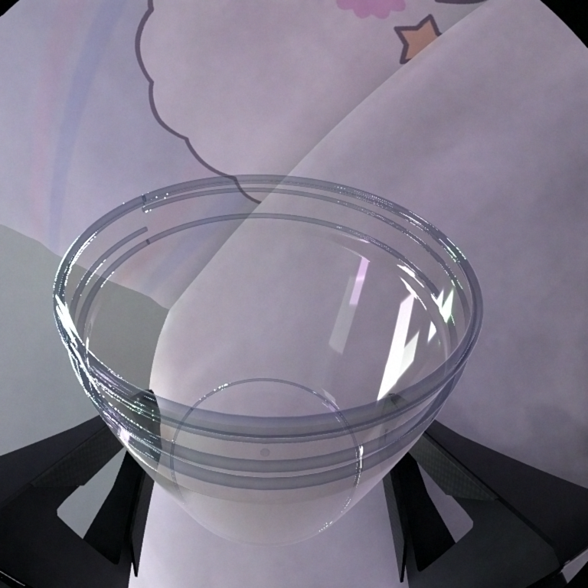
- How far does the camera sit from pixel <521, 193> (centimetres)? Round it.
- Approx. 11 cm.
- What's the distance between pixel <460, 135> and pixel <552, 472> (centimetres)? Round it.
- Approx. 20 cm.
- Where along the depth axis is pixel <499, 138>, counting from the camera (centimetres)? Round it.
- Approx. 14 cm.
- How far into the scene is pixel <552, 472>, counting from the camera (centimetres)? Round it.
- Approx. 6 cm.
